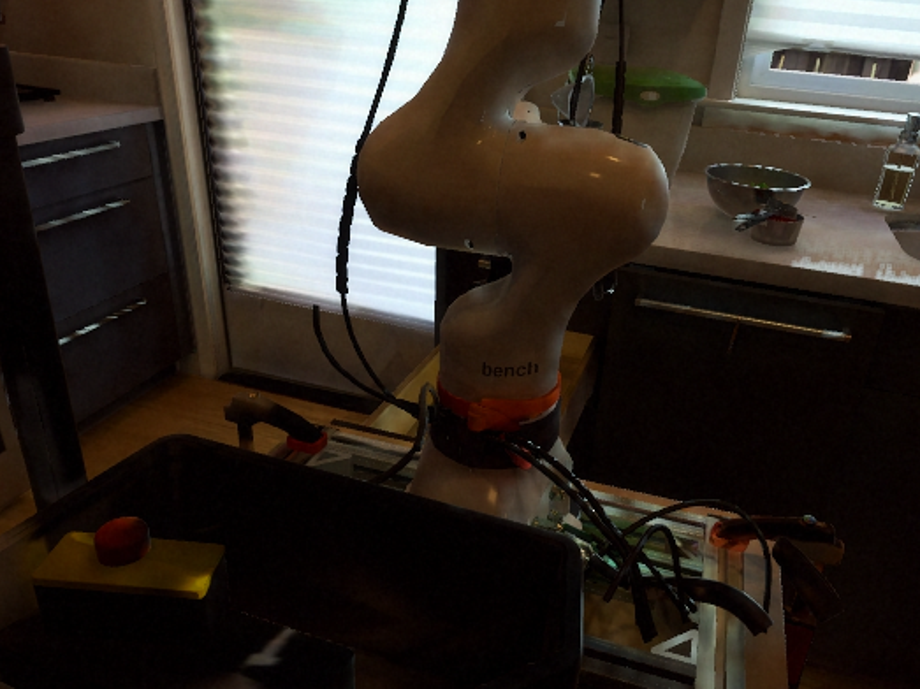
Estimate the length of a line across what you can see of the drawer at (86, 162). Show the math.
Real size ≈ 14.9 cm
Edges: (81, 133), (92, 191)
Size in the image = √((92 − 81)² + (191 − 133)²) = 59 px
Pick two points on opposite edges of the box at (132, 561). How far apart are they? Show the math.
Real size ≈ 7.6 cm
Edges: (126, 641), (136, 517)
Size in the image = √((136 − 126)² + (641 − 517)²) = 124 px
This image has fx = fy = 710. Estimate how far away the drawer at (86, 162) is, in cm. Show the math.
Depth = focal length × real size ÷ size in the image = 710 × 14.9 ÷ 59 = 179.3 cm
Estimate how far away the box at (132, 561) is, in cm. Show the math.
Depth = focal length × real size ÷ size in the image = 710 × 7.6 ÷ 124 = 43.5 cm
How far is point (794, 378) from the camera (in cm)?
116.3
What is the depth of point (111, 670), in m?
0.43
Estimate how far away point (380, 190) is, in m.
0.56
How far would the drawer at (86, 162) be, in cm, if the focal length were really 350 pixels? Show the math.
Depth = focal length × real size ÷ size in the image = 350 × 14.9 ÷ 59 = 88.4 cm
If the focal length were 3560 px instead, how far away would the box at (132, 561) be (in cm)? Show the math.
Depth = focal length × real size ÷ size in the image = 3560 × 7.6 ÷ 124 = 218.2 cm
